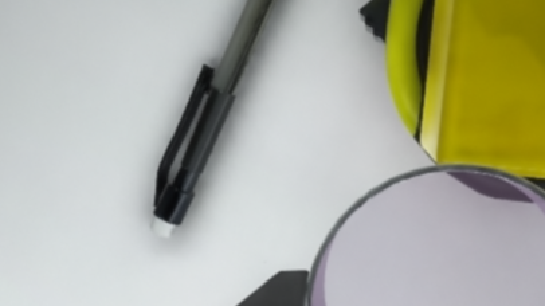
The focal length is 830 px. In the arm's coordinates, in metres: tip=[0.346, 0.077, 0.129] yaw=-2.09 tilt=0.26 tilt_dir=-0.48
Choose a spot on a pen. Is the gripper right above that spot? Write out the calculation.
Pen: pixel (228, 82)
Spot straight below the gripper: (397, 188)
Error right in the image ≈ -0.044 m
Error up in the image ≈ 0.031 m
Image right, in the arm's axes = (cos(yaw), sin(yaw)) = (cos(-2.09), sin(-2.09)) = (-0.496, -0.868)
Image up, in the arm's axes = (-sin(yaw), cos(yaw)) = (0.868, -0.496)
Move = error right × image right + error up × image up = -0.044 × (-0.496, -0.868) + 0.031 × (0.868, -0.496) = (0.049, 0.023) m
New position = tip + move = (0.346, 0.077) + (0.049, 0.023) = (0.395, 0.100) m
Length of the move = √(0.049² + 0.023²) = 0.054 m
Lined up (within 0.02 m)? 0.054 ≥ 0.02, so no
